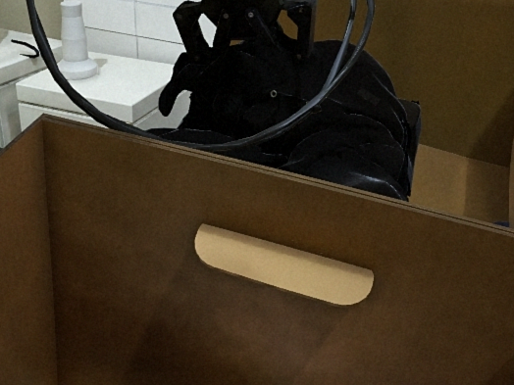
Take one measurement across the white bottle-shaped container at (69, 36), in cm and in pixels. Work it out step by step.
Real size ≈ 21.5 cm
Edges: (61, 2), (81, 79)
Apparent size = √((81 - 61)² + (79 - 2)²) = 80 px
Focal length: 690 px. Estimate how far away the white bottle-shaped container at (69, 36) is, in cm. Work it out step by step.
Distance from the camera = focal length × real size / apparent size = 690 × 21.5 / 80 = 185.4 cm
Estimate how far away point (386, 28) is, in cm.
113.2
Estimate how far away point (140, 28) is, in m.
2.094
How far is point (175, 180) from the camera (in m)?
0.396
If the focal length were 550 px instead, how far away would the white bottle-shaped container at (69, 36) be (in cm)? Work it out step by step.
Distance from the camera = focal length × real size / apparent size = 550 × 21.5 / 80 = 147.8 cm
